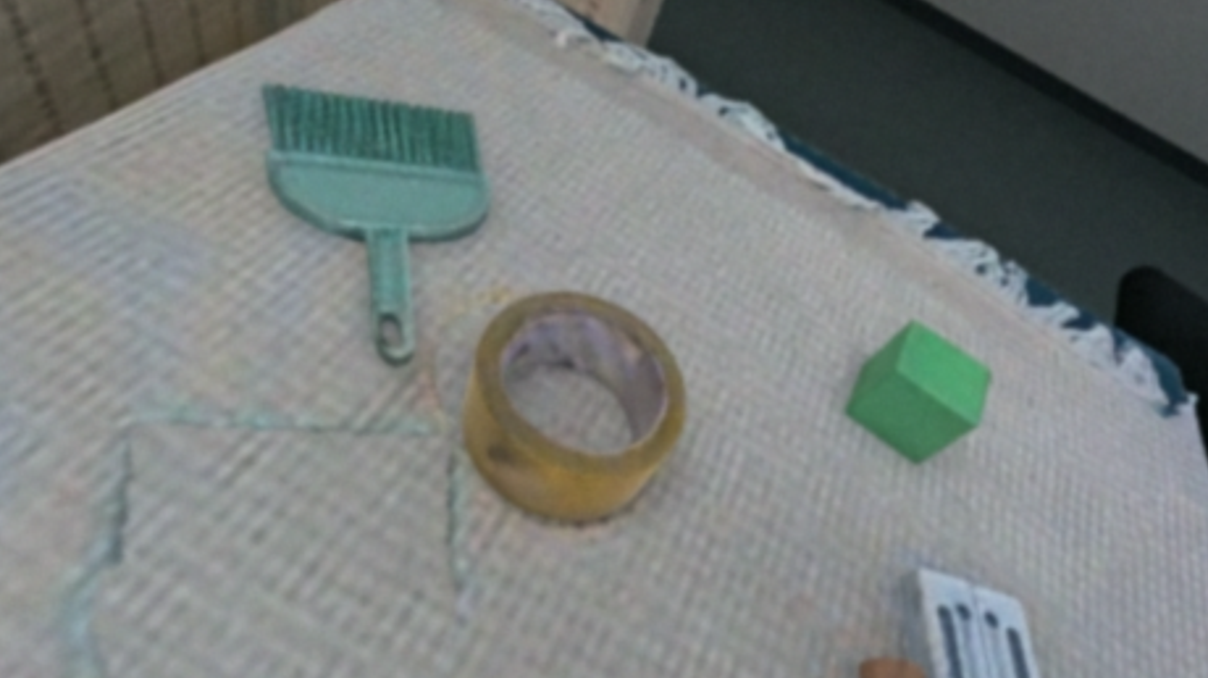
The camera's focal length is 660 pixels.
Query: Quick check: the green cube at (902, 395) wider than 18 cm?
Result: no
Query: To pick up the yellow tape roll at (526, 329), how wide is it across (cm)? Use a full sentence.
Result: The yellow tape roll at (526, 329) has a width of 9.2 cm.
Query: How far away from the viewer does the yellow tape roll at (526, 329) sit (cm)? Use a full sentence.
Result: The yellow tape roll at (526, 329) sits 31.0 cm from the camera.
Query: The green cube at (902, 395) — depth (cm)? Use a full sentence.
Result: The distance from the camera to the green cube at (902, 395) comes out to 37.0 cm.
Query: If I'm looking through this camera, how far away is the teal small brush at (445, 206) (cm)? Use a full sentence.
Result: The estimated depth of the teal small brush at (445, 206) from the camera is 37.6 cm.
